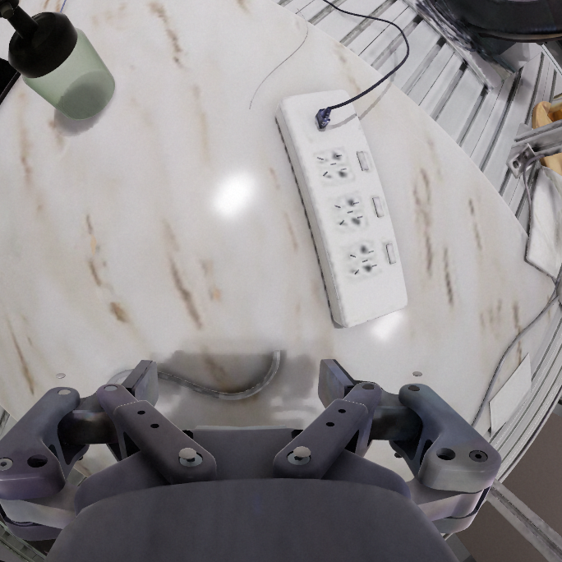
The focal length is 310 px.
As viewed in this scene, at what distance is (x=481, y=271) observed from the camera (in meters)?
0.321

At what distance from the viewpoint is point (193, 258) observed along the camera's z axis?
0.869 ft

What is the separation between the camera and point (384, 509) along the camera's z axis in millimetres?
31

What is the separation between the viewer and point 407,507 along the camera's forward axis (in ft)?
0.110

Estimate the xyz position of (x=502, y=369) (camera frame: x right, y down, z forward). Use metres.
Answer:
(0.316, 0.122, 0.344)

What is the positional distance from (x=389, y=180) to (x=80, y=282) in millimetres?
323

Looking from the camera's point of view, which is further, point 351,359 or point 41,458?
point 351,359

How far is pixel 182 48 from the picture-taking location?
243mm

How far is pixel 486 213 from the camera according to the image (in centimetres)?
31.7

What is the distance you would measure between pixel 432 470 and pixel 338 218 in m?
0.217

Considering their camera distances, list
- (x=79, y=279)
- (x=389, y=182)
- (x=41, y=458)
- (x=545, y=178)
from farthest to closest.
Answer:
(x=545, y=178)
(x=389, y=182)
(x=79, y=279)
(x=41, y=458)

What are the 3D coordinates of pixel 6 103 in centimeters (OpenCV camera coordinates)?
(-31.2, -21.3, 20.8)

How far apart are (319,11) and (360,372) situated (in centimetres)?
41.7

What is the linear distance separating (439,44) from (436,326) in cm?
38.7

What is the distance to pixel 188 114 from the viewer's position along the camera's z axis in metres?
0.252

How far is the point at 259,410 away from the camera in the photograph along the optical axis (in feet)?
0.945

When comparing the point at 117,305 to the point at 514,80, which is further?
the point at 514,80
